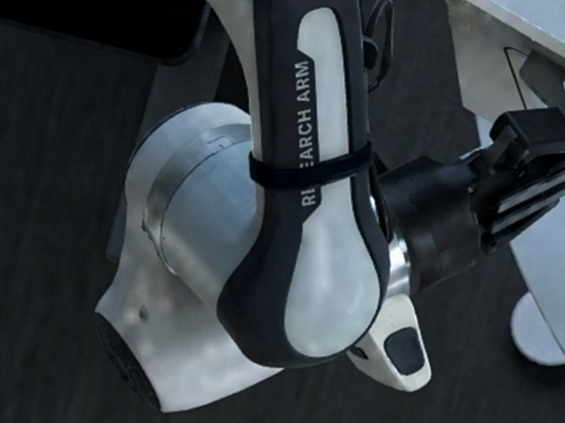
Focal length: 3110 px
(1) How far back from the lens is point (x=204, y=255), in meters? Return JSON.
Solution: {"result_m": 1.72}
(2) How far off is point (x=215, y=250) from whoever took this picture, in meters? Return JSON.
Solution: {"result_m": 1.71}
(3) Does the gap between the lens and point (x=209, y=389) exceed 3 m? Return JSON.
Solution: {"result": false}
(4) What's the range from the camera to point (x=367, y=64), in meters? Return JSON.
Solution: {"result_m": 1.69}
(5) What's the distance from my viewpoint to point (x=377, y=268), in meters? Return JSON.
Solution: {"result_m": 1.71}
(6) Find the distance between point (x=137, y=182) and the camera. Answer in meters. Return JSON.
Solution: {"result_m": 1.77}
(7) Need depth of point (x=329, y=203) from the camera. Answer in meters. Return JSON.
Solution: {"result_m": 1.68}
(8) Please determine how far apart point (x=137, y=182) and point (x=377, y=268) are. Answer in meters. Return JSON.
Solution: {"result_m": 0.16}
